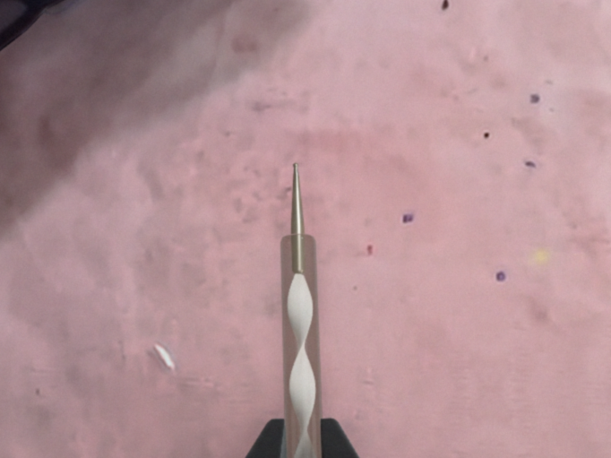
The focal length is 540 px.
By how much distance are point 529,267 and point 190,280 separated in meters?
0.088

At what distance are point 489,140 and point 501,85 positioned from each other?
0.055ft

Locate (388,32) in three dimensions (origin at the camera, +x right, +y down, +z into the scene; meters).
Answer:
(0.024, -0.056, 0.153)

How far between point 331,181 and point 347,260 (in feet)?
0.071

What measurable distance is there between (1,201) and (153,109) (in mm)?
47

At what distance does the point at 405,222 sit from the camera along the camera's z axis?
0.469ft

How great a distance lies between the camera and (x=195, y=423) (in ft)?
0.439

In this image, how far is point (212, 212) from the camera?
14.4 cm

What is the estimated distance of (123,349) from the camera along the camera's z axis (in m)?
0.137

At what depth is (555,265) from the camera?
5.52 inches

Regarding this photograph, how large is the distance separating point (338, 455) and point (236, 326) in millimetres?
55

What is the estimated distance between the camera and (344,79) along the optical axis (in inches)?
5.93

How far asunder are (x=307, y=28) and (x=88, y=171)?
7.3cm

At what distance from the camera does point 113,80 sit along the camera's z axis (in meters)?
0.151

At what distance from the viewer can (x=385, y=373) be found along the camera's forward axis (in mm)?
136

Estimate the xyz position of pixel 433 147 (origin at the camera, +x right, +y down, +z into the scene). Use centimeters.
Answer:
(3.5, -2.2, 14.7)

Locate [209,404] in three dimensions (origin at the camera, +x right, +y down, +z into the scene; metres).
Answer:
(-0.024, 0.043, 0.135)

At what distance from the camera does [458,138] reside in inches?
5.79
